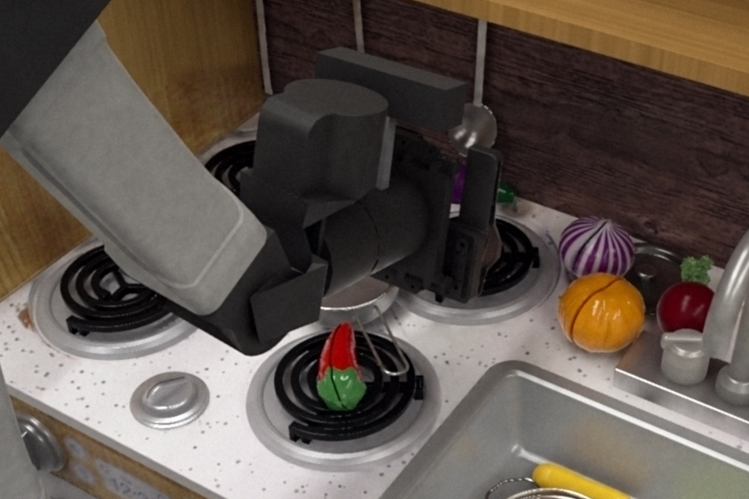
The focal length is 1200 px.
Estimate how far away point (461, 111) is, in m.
0.697
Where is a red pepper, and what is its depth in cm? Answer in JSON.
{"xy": [341, 353], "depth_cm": 82.5}
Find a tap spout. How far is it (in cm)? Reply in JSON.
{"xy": [743, 278], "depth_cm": 68.5}
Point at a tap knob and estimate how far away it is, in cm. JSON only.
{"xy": [690, 363], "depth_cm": 82.5}
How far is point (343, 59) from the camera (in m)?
0.703
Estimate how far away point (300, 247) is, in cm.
64.8
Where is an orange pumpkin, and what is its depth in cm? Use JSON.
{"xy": [596, 313], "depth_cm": 85.7}
